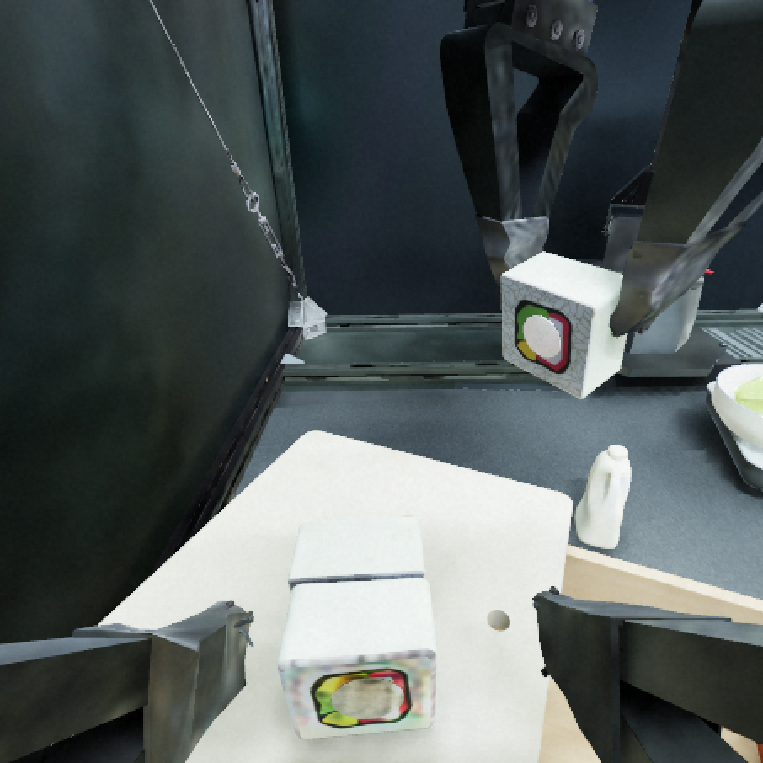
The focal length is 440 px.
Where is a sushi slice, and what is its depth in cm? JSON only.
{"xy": [560, 349], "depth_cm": 14.5}
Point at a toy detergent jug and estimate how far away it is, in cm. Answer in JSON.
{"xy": [605, 474], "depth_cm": 29.0}
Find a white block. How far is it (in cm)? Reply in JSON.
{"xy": [330, 659], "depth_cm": 9.8}
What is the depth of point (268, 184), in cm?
55.6
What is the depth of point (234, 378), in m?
0.428
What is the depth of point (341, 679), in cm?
10.2
